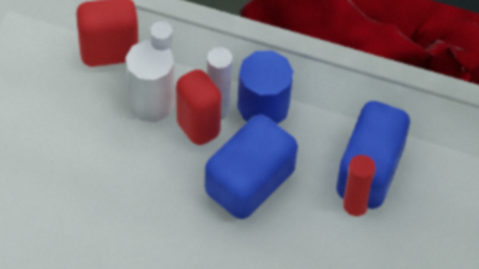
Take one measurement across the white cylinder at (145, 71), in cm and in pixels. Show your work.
Physical span: about 1.5 cm
Opposite edges: (126, 71), (173, 71)
Apparent span = 173 - 126 = 47 px
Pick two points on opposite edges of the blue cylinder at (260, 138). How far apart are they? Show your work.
Physical span: about 5.4 cm
Opposite edges: (232, 216), (288, 61)
Apparent span = sqrt((288 - 232)^2 + (216 - 61)^2) = 165 px
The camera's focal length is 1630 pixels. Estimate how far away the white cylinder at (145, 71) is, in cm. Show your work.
Depth = focal length * physical span / apparent span = 1630 * 1.5 / 47 = 52.0 cm
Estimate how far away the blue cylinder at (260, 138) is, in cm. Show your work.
Depth = focal length * physical span / apparent span = 1630 * 5.4 / 165 = 53.3 cm
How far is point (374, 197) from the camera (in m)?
0.511
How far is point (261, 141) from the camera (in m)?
0.516
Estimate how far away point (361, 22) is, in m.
0.758
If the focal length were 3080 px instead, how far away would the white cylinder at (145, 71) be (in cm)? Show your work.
Depth = focal length * physical span / apparent span = 3080 * 1.5 / 47 = 98.3 cm
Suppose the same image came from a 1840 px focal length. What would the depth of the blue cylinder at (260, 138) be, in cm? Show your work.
Depth = focal length * physical span / apparent span = 1840 * 5.4 / 165 = 60.2 cm
